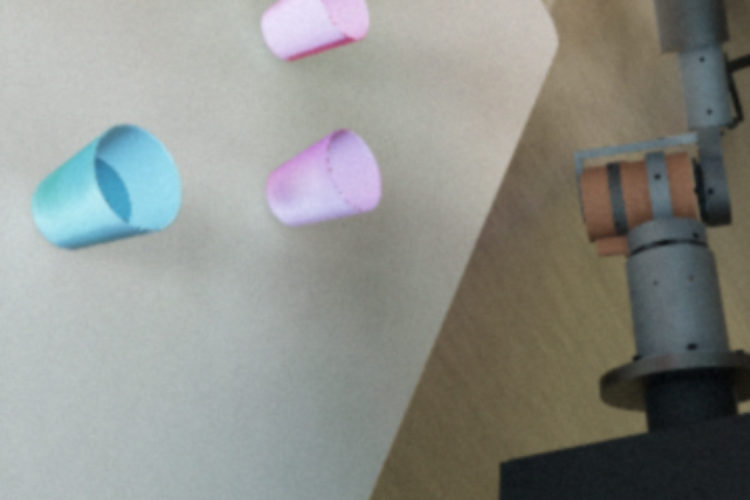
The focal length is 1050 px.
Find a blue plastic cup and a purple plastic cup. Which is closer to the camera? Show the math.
Blue plastic cup: pixel (130, 198), depth ≈ 74.7 cm
Purple plastic cup: pixel (351, 182), depth ≈ 95.2 cm
Comparison: 74.7 < 95.2
Answer: blue plastic cup
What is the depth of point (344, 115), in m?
1.08
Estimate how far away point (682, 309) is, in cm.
104.9
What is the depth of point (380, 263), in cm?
105.1
